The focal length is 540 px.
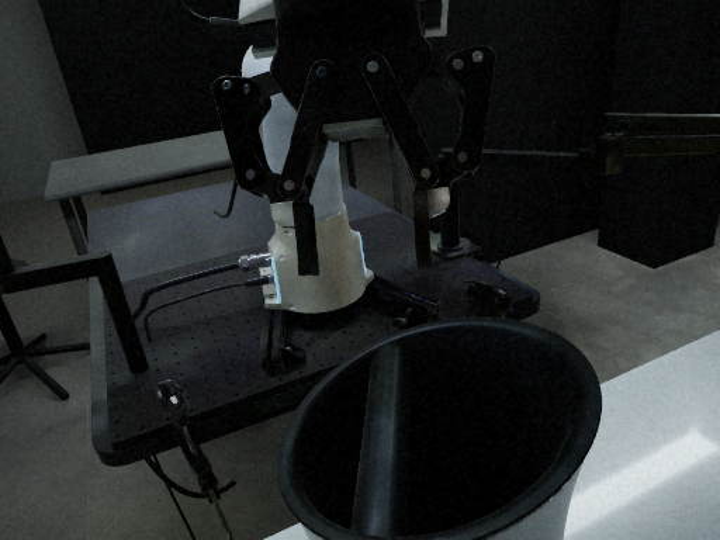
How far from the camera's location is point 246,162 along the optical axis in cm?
26.6

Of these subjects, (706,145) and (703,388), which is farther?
(706,145)

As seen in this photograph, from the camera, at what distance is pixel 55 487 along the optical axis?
1646 mm

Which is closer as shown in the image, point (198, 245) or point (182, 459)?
point (198, 245)

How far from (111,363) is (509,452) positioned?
657mm

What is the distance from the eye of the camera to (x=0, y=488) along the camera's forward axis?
1664 mm

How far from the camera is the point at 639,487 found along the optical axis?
1.390 feet

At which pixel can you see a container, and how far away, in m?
(519, 414), 0.335 m

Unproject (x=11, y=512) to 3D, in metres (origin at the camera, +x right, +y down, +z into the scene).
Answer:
(-1.007, 0.702, 1.574)

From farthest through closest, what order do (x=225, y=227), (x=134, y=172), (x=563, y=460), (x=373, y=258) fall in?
(x=134, y=172) > (x=225, y=227) > (x=373, y=258) > (x=563, y=460)

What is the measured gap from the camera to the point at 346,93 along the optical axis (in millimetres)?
261

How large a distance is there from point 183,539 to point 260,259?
95.7cm

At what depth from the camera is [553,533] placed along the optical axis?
25.7 centimetres

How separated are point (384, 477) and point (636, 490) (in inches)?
10.38

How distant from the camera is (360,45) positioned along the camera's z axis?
26.1 centimetres

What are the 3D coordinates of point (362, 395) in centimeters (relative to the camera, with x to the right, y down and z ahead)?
(0.1, 8.5, 36.6)

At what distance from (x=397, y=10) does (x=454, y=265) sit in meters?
0.77

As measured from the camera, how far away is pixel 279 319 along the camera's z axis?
0.82m
